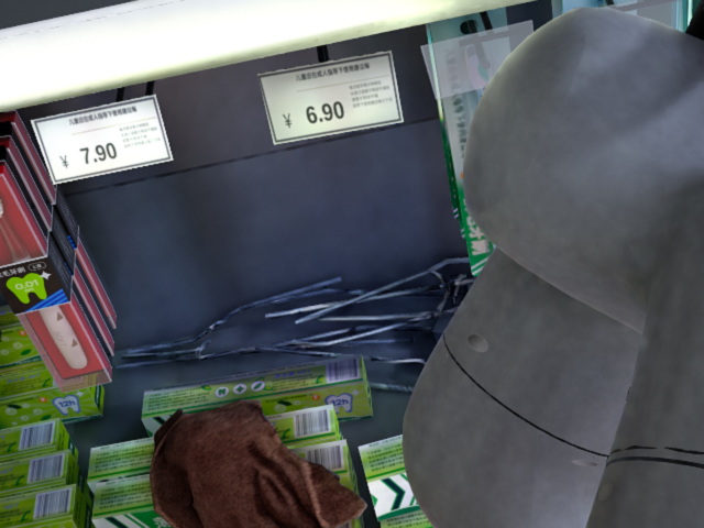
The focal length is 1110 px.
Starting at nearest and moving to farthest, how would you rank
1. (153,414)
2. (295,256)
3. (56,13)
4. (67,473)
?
1. (56,13)
2. (67,473)
3. (153,414)
4. (295,256)

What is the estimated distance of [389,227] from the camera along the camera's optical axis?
38.81 inches

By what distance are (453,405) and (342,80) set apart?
0.580 feet

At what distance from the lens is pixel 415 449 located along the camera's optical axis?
0.534 meters

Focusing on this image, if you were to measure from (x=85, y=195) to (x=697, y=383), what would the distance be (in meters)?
0.709

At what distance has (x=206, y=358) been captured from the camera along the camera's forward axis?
3.278ft

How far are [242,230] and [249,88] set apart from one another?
0.471 ft

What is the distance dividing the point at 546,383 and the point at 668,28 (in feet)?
0.547

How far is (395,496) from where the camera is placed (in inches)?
30.79

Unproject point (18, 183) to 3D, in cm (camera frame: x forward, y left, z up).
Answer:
(68.9, 20.7, 5.0)

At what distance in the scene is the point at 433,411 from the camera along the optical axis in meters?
0.524

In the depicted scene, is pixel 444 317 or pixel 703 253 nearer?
pixel 703 253

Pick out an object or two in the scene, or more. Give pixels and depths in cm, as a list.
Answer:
- price label (136,141): 57.7 cm
- green box (100,464): 82.6 cm

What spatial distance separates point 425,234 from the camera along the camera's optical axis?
0.996 m

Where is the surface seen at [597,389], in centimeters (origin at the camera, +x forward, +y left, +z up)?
(48.6, -10.8, -5.5)

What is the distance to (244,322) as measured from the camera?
1.042 m

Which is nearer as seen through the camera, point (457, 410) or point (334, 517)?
point (457, 410)

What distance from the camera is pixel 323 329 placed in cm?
102.0
